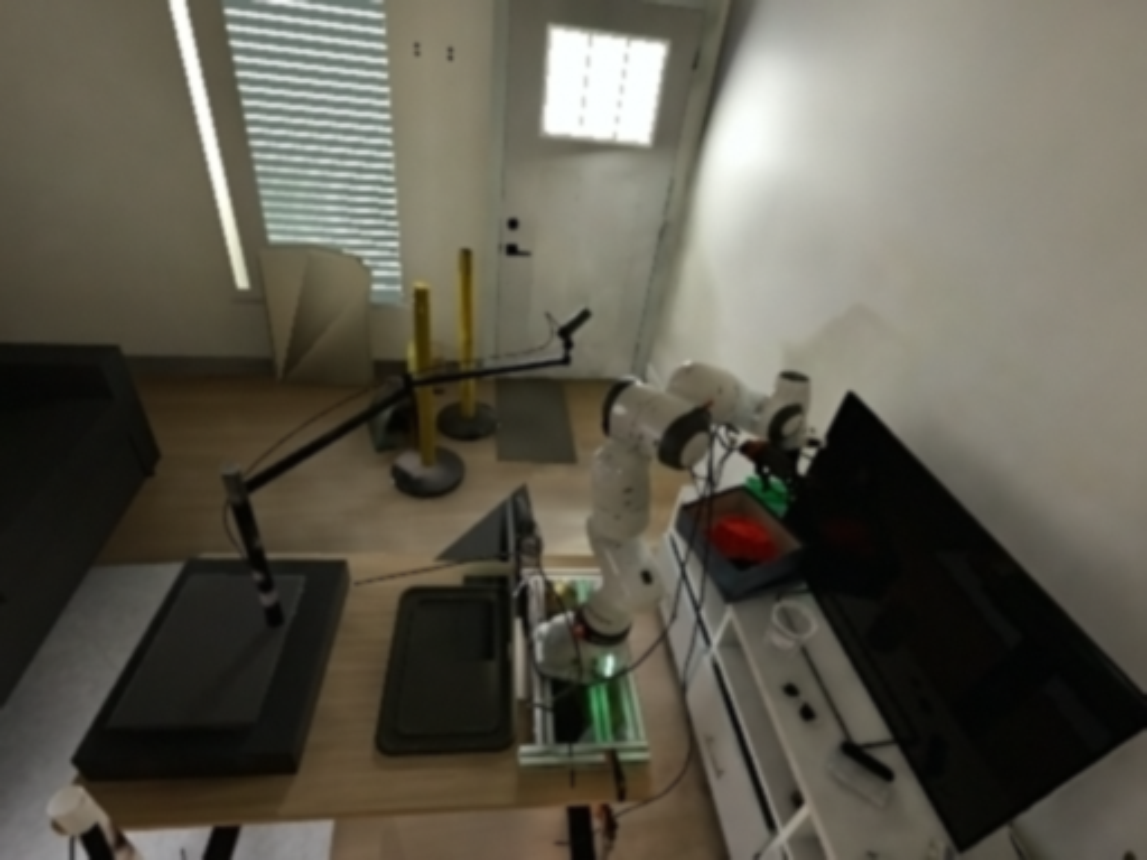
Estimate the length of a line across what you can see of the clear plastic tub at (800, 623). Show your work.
Actual size ≈ 15.7 cm
Opposite edges: (767, 649), (804, 607)
Size in the image = √((804 - 767)² + (649 - 607)²) = 56 px
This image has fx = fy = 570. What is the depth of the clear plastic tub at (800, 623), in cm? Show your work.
Depth = focal length × actual size / size in the image = 570 × 15.7 / 56 = 159.8 cm
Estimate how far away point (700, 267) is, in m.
3.081
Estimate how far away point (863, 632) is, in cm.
154.6
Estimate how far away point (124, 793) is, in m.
1.085
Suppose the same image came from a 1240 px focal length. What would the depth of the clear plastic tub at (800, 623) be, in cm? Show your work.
Depth = focal length × actual size / size in the image = 1240 × 15.7 / 56 = 347.6 cm
